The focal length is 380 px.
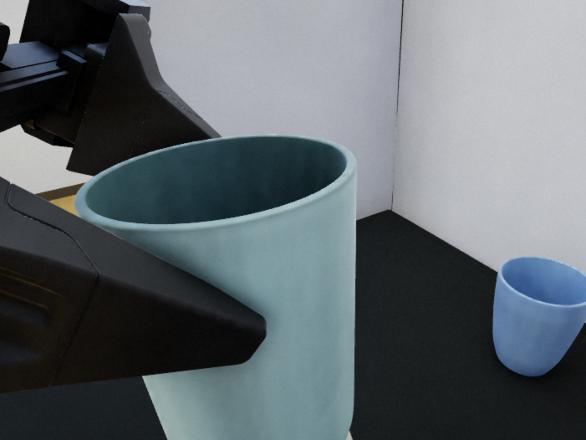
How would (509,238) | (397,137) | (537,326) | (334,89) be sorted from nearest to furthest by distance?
(537,326)
(509,238)
(334,89)
(397,137)

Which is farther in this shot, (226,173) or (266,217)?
(226,173)

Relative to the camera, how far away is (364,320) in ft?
1.561

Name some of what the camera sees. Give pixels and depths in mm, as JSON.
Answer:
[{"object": "blue cup", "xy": [526, 306], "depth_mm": 342}]

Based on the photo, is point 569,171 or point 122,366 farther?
point 569,171

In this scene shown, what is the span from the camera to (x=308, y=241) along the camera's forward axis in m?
0.079

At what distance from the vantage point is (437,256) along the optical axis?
0.581 metres

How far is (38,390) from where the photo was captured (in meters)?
0.423

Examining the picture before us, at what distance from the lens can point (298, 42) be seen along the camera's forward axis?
1.742 ft

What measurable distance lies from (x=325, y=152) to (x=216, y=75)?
1.421 feet

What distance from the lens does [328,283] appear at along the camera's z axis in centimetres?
8.8

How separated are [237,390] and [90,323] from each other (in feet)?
0.133

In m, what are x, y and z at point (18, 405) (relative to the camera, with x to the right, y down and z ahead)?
(-0.295, 0.200, 0.408)

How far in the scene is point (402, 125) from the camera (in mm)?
658

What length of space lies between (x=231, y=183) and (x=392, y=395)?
33.4 cm

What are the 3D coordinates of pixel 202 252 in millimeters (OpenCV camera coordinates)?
(-17, 6, 71)

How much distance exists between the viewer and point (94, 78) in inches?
5.16

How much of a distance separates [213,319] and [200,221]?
7.4 centimetres
